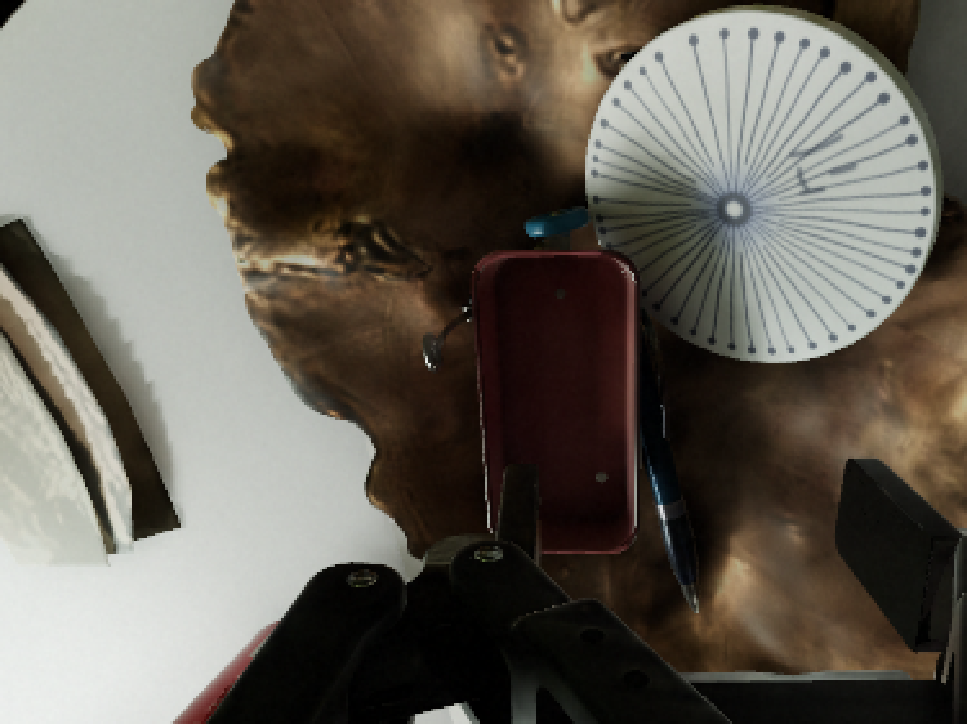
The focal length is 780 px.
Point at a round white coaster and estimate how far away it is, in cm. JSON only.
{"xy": [790, 197], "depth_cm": 21.2}
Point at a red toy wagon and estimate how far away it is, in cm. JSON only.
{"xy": [553, 297], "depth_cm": 24.7}
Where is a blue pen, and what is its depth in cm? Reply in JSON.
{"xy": [676, 544], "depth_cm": 28.5}
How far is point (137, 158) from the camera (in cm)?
31.9
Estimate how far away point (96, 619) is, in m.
0.447
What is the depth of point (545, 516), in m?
0.275
